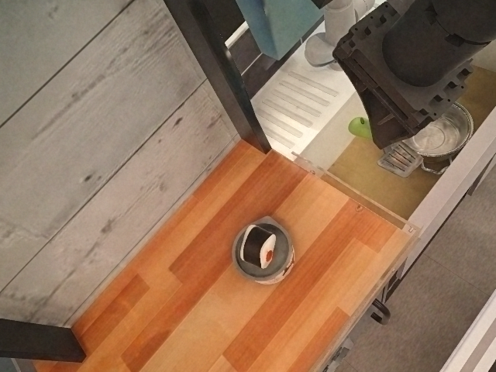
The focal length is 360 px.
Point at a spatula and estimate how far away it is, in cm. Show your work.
Location: (407, 171)
Edge pixels: (390, 172), (409, 146)
Apparent size = √((409 − 390)² + (172 − 146)²) = 32 px
Actual size ≈ 3.5 cm
Depth = focal length × actual size ÷ apparent size = 360 × 3.5 ÷ 32 = 39.4 cm
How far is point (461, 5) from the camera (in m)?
0.210
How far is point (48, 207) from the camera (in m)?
0.327
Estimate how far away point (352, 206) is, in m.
0.398
